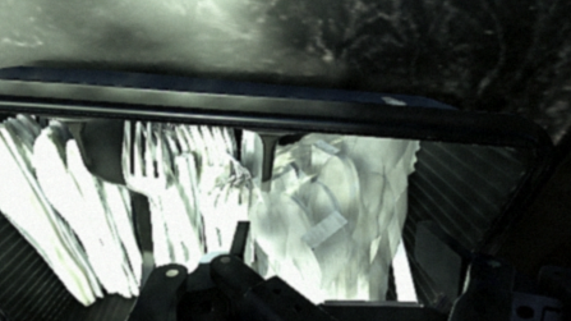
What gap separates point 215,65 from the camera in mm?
179

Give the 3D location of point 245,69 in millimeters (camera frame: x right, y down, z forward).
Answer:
(-26, -57, 181)

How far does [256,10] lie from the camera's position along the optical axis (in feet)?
0.54

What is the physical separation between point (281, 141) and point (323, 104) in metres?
0.09

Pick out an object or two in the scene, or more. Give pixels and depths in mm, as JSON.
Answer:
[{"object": "plastic fork", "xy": [143, 184], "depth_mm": 165}]

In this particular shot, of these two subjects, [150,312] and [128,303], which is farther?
[128,303]

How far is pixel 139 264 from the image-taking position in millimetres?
226

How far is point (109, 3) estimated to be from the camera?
158 millimetres

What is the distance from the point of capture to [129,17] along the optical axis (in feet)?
0.53

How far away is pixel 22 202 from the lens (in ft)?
0.56

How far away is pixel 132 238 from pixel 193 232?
0.160 feet

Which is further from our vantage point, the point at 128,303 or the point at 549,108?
the point at 128,303

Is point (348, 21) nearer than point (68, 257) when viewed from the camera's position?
Yes

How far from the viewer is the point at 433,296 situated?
18.8cm

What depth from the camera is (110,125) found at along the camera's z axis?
142 mm

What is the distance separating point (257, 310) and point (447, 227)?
5.44 inches

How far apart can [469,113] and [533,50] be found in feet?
0.36

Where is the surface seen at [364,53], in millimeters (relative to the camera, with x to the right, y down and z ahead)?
(46, -65, 181)
